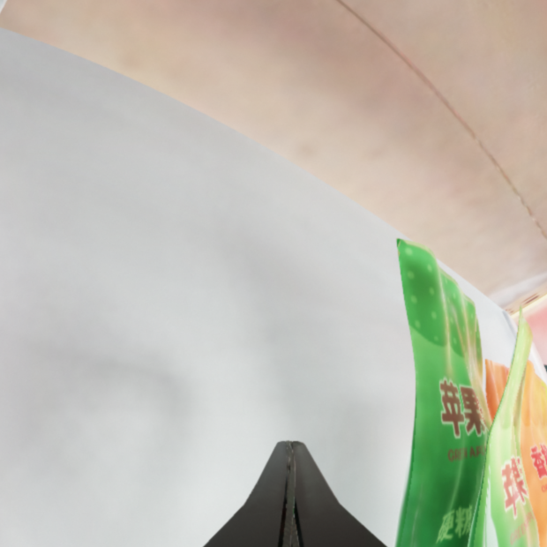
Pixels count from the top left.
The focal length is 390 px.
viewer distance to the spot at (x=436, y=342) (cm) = 12.7
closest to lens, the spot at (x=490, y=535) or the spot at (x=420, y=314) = spot at (x=490, y=535)
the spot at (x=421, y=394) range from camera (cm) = 11.6
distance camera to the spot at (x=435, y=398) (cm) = 11.8
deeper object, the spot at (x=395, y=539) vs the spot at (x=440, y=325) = spot at (x=440, y=325)
